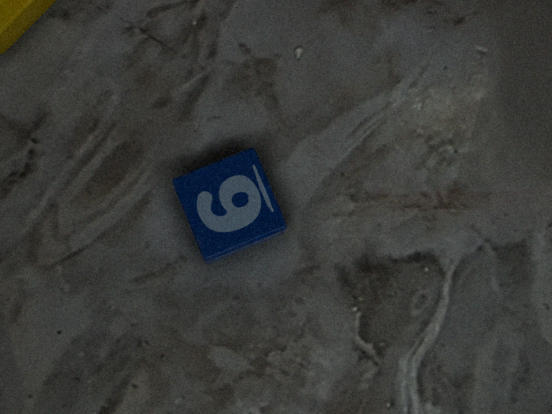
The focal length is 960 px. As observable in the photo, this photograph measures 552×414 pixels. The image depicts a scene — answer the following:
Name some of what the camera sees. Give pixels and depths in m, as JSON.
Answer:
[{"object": "blue square block", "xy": [239, 191], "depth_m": 0.297}]

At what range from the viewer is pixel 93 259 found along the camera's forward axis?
30.7 cm

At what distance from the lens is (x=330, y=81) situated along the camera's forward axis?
320 mm

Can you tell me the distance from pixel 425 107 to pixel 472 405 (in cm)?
9.8

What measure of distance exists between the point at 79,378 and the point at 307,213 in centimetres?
8.9

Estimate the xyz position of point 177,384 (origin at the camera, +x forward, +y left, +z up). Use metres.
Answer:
(0.303, 0.031, -0.056)

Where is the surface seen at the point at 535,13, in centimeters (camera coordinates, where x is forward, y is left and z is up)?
(32.7, -8.8, 6.6)

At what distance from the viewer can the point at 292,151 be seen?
1.035 feet

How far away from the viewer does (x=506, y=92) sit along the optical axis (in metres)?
0.322

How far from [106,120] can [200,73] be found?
34 millimetres

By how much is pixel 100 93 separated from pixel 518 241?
145 mm

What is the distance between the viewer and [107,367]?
30.2 centimetres

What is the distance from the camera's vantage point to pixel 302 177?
314mm

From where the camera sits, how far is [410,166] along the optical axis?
317 mm

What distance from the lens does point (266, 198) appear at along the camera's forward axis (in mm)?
297
